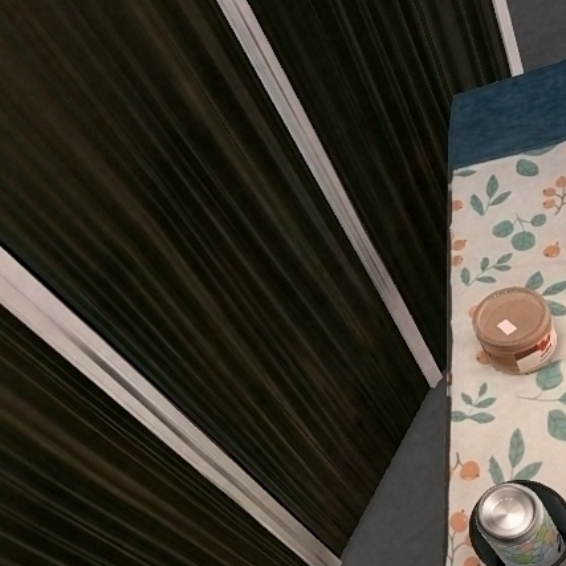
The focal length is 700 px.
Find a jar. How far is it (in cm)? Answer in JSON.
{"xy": [545, 351], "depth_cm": 79.7}
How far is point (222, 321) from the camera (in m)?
1.156
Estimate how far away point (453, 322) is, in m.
0.910
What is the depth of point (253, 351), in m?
1.227
